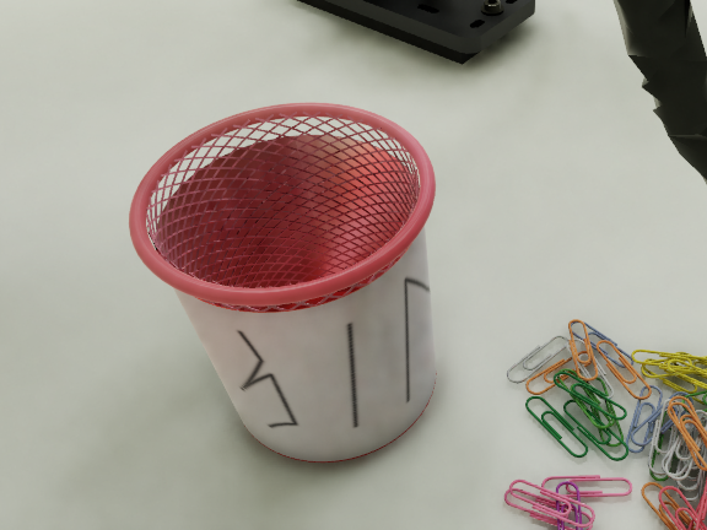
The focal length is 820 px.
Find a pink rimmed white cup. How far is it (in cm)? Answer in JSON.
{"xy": [334, 276], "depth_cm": 22.4}
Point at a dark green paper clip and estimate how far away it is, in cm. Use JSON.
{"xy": [546, 426], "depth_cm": 29.8}
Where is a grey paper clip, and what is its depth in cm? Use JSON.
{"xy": [541, 362], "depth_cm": 31.9}
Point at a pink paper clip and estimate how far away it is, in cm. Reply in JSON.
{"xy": [616, 495], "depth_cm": 27.8}
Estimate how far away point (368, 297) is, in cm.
24.1
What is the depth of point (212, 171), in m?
0.282
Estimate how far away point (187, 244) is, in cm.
27.7
